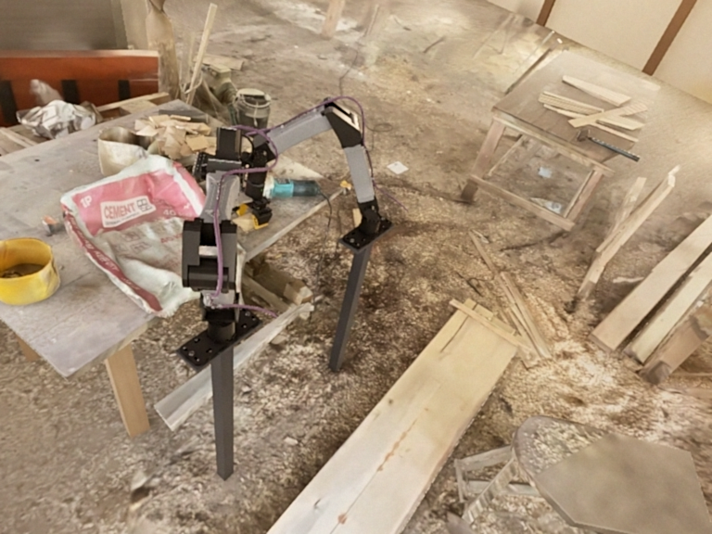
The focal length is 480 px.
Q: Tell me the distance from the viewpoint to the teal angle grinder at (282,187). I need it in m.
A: Approx. 1.63 m.
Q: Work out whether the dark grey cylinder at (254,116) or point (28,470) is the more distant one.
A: The dark grey cylinder at (254,116).
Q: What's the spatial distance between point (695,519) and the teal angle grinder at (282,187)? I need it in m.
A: Approx. 1.65 m.
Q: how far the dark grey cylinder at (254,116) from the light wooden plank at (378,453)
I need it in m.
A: Approx. 2.23 m.
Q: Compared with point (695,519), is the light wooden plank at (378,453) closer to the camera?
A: No.
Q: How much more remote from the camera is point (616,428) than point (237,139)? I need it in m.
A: Approx. 1.13 m.
